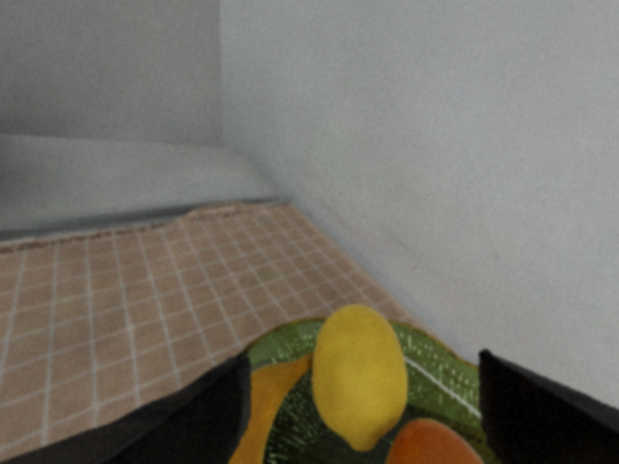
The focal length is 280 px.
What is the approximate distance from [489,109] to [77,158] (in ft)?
3.436

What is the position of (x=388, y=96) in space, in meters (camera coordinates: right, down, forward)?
(0.147, -0.246, 0.473)

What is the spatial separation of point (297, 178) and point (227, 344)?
506 millimetres

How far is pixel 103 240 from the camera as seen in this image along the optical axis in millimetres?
584

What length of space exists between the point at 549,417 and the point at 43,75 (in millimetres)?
1325

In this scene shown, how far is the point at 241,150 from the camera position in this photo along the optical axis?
3.692ft

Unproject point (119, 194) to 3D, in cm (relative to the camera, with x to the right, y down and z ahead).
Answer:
(-45.0, -9.6, 74.0)

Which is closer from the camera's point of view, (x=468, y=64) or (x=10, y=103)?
(x=468, y=64)

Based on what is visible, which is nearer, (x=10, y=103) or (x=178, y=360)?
(x=178, y=360)

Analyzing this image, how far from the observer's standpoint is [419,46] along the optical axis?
40.3 centimetres

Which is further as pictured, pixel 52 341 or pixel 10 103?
pixel 10 103

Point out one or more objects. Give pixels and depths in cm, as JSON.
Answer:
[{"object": "yellow lemon", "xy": [352, 401], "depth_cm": 15.9}]

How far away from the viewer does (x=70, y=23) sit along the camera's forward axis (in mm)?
899

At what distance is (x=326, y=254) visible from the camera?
0.623 meters

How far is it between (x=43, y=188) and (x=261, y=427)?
83.0 centimetres

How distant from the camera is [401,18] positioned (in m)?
0.420

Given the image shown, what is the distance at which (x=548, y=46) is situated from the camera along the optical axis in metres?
0.271

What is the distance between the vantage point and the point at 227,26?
101.1 centimetres
